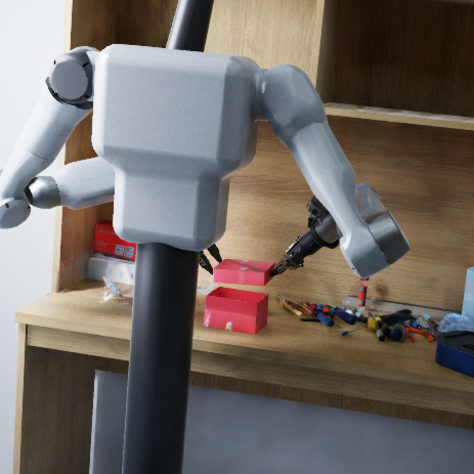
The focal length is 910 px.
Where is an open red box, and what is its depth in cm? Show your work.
Pixel: (241, 309)
Edge pixels: (204, 305), (267, 315)
Size in the image = √((267 − 204)² + (315 − 305)²) = 64 px
True size ≈ 15.4 cm
Depth = focal length × true size ÷ size in the image = 910 × 15.4 ÷ 64 = 219.0 cm
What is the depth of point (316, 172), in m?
1.683
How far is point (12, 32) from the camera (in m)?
2.493
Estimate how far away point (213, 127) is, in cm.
170.1
